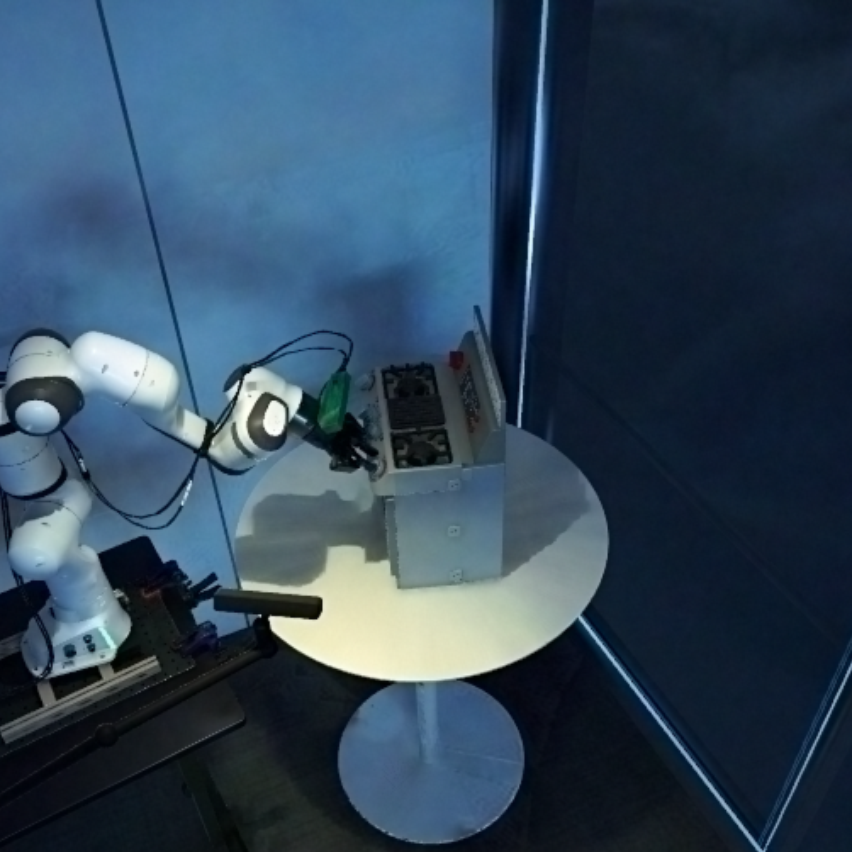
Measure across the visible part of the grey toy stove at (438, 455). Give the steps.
Actual size ≈ 52.0 cm
Edge pixels: (424, 361), (459, 585)
Size in the image = √((459 − 424)² + (585 − 361)²) = 227 px
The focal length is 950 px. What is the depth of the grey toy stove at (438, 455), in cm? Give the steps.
Distance from the camera = focal length × actual size / size in the image = 950 × 52.0 / 227 = 217.6 cm
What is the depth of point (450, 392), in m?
2.133
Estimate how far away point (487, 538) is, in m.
2.110
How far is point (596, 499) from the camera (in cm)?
238.3
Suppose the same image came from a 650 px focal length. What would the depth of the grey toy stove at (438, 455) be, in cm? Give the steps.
Distance from the camera = focal length × actual size / size in the image = 650 × 52.0 / 227 = 148.9 cm
